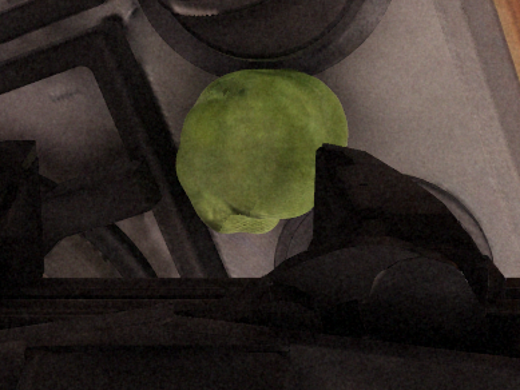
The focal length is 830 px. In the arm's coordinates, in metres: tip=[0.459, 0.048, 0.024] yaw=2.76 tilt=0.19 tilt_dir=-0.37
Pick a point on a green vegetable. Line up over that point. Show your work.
Green vegetable: pixel (245, 127)
Spot straight below the gripper: (197, 174)
Gap right in the picture ≈ 0.011 m
Gap up in the picture ≈ 0.013 m
Picture right, in the arm's axes = (cos(yaw), sin(yaw)) = (cos(2.76), sin(2.76)) = (-0.928, 0.372)
Picture up, in the arm's axes = (-sin(yaw), cos(yaw)) = (-0.372, -0.928)
Move = gap right * picture right + gap up * picture up = 0.011 * (-0.928, 0.372) + 0.013 * (-0.372, -0.928) = (-0.015, -0.008) m
New position = tip + move = (0.459, 0.048) + (-0.015, -0.008) = (0.444, 0.040) m
Distance to move = sqrt((-0.015)^2 + (-0.008)^2) = 0.017 m
Lined up before moving (within 0.02 m)? 0.017 < 0.02, so yes
